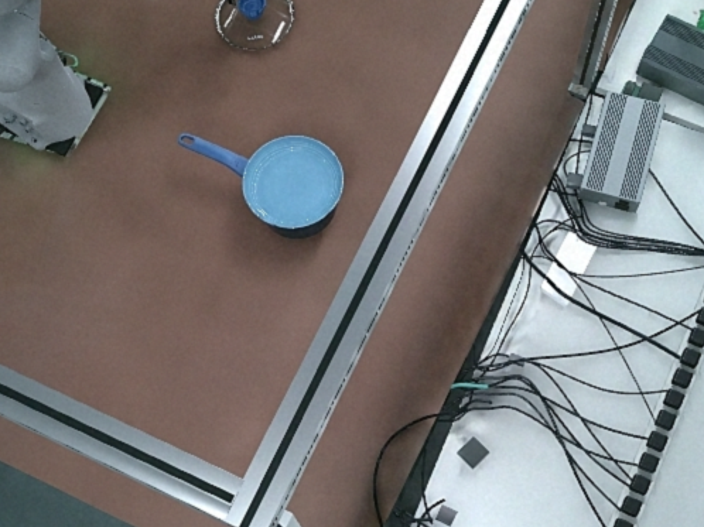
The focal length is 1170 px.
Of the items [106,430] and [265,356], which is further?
[265,356]

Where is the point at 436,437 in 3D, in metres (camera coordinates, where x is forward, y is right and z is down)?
(2.280, 0.164, 0.338)

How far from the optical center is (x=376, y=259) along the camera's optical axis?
1.11 m

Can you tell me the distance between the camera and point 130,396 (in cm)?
227.8

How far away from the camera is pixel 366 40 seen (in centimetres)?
253.5

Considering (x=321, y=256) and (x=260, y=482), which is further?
(x=321, y=256)

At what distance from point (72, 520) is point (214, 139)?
1106 millimetres

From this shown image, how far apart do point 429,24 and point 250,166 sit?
531 millimetres

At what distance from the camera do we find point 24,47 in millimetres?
2126

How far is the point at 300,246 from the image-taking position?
7.783 feet

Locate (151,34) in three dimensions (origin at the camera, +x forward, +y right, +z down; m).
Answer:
(2.567, -0.435, -0.498)

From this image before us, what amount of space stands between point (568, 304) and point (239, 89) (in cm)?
82.8

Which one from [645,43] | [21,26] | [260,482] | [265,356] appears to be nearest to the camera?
[260,482]

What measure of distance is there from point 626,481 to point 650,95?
31.66 inches

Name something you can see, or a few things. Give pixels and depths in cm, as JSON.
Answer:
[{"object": "dark blue pot", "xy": [235, 161], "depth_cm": 234.1}, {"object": "light blue plate", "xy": [294, 182], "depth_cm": 232.6}]

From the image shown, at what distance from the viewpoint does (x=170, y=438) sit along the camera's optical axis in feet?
7.36

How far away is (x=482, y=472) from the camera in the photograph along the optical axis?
2197 millimetres

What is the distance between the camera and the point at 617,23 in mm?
2514
